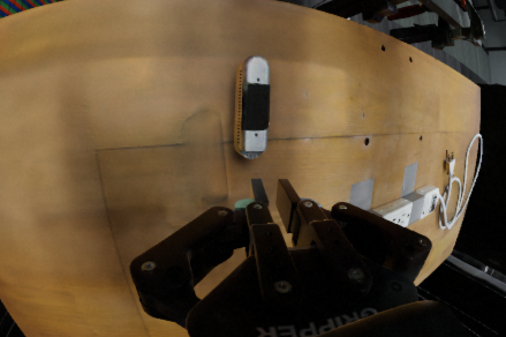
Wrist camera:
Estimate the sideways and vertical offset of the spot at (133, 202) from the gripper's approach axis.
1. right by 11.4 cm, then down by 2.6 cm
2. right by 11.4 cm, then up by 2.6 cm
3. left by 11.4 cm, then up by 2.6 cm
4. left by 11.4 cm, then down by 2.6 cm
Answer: 4
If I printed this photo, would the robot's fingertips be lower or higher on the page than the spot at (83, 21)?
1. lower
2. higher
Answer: 1
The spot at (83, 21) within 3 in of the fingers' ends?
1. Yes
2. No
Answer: 2
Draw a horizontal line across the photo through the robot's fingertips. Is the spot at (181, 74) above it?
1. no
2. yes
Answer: 2
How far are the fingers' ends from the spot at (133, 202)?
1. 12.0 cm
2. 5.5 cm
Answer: 1
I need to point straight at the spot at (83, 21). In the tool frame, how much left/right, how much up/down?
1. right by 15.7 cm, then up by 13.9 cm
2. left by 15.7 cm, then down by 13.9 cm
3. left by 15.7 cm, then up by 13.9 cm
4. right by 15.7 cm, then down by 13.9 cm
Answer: 3
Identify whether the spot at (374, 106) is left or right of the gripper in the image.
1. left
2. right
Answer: 2
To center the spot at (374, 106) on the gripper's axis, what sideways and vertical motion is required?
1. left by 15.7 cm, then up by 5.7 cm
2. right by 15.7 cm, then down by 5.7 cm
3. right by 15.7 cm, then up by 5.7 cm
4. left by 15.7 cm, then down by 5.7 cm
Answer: 3
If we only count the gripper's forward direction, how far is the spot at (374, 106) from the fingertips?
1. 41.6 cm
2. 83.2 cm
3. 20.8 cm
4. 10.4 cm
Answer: 4
